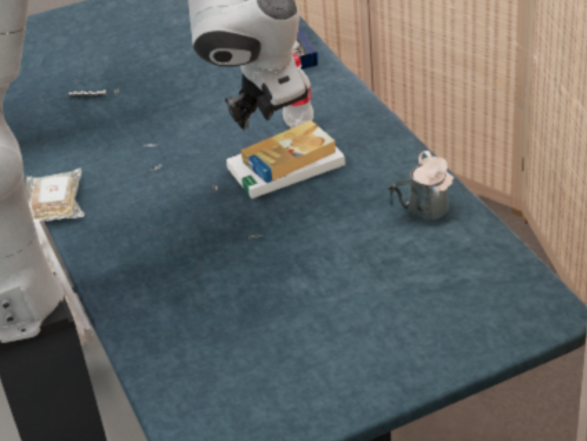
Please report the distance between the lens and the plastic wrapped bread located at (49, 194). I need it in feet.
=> The image puts the plastic wrapped bread located at (49, 194) at a depth of 7.3 feet.
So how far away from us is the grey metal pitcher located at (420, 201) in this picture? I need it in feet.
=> The grey metal pitcher located at (420, 201) appears at a camera distance of 6.9 feet.
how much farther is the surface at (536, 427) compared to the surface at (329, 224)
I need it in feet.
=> Relative to the surface at (329, 224), the surface at (536, 427) is further back by 1.8 feet.
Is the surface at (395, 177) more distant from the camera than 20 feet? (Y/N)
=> N
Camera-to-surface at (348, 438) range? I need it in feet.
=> The camera is separated from the surface at (348, 438) by 5.7 feet.
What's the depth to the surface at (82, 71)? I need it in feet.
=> The surface at (82, 71) is at a depth of 8.6 feet.
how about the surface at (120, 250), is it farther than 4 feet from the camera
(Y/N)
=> Y
